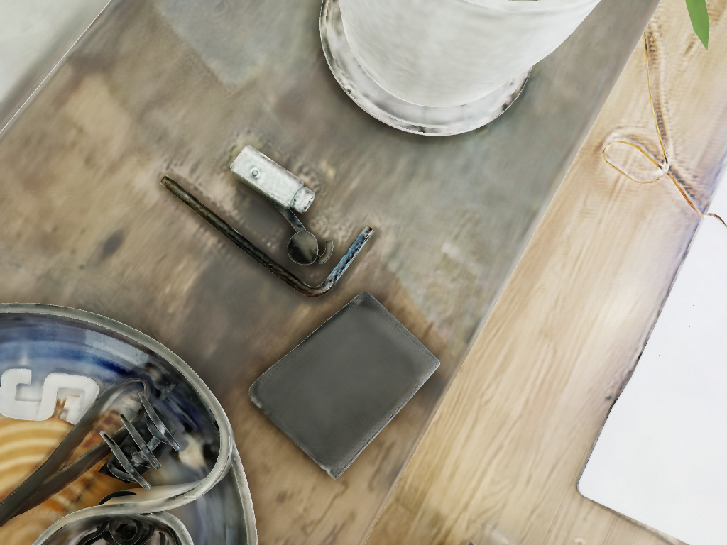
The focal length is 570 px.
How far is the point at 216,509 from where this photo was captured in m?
0.355

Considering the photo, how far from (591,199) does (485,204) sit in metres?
0.957

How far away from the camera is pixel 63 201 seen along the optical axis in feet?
1.289

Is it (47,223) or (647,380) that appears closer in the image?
(47,223)

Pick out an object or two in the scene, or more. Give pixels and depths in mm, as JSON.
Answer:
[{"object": "wallet", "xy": [344, 407], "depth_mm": 372}, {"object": "hex key", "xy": [358, 246], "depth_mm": 410}]

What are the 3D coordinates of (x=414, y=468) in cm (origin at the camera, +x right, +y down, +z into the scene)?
(10.2, 38.7, 113.2)

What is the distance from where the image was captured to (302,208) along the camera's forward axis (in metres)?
0.399

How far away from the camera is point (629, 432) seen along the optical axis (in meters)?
1.195

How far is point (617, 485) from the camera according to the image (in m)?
1.173

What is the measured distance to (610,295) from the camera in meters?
1.253

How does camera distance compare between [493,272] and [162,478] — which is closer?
[162,478]

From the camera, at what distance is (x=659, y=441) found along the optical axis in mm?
1201

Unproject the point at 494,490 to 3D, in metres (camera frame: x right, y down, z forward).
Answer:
(0.262, 0.435, 1.146)

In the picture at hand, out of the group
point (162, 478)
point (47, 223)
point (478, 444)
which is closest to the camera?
point (162, 478)

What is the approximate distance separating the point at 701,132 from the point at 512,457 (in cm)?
88.5

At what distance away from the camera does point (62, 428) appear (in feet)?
1.170

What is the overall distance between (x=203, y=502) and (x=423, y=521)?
2.824ft

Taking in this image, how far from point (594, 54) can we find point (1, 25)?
17.04 inches
